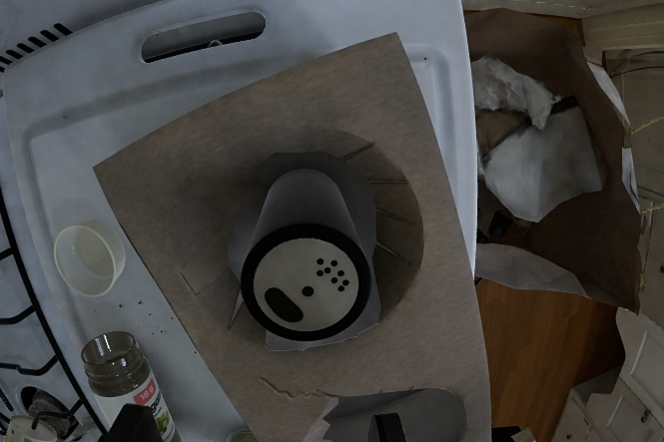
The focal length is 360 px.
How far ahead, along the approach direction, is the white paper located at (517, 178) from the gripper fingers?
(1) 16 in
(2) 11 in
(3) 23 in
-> 2
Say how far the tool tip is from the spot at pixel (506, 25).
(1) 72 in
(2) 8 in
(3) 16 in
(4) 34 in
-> 3
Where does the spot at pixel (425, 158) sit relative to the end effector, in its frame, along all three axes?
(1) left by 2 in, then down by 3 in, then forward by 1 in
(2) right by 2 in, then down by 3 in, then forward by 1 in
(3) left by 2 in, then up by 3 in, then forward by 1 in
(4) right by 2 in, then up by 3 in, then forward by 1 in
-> 4
